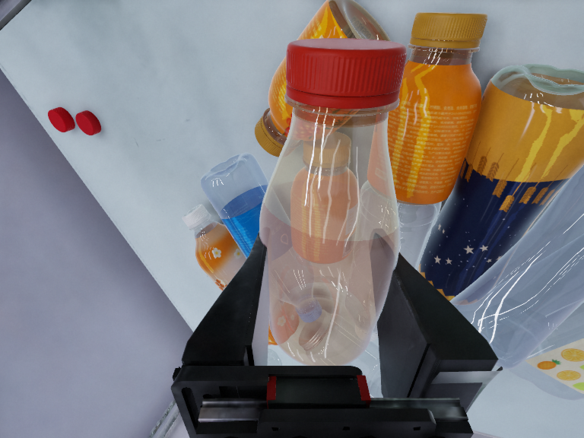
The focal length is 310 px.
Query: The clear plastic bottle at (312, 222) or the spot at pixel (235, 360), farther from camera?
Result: The clear plastic bottle at (312, 222).
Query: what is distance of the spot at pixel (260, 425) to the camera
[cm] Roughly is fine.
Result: 9 centimeters.
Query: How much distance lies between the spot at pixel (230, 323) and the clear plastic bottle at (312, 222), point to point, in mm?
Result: 48 millimeters.
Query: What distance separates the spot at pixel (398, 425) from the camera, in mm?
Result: 86 millimeters.
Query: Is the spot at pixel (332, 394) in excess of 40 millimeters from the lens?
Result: Yes.
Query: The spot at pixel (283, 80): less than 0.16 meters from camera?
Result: No.
